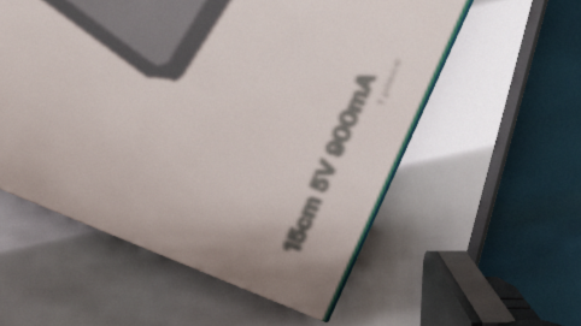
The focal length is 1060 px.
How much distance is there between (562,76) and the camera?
0.215m

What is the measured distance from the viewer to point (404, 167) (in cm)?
21.0

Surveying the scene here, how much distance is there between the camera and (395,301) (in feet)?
0.704

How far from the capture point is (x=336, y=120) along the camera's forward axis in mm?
185

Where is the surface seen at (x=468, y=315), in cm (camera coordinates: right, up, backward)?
(2.6, -2.3, -15.9)

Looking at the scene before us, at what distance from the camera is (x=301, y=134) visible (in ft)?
0.606

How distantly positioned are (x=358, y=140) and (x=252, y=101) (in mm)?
20

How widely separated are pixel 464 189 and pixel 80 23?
0.272 feet

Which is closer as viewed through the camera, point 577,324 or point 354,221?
point 354,221

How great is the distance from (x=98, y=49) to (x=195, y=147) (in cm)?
2.4

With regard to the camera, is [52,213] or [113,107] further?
[52,213]

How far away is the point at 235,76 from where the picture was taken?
0.182 metres

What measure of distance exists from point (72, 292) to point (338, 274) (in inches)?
2.21

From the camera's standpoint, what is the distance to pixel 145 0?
0.179 meters

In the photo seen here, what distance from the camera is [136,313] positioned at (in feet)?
0.694

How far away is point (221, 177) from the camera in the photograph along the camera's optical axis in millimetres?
185

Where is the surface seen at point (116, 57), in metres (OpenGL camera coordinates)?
(-0.030, 0.018, -0.180)

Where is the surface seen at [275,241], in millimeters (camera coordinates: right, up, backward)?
(-3, -14, -188)

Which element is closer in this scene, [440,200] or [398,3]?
[398,3]

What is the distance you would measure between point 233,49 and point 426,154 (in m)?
0.050

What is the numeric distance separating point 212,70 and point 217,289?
5.1 centimetres
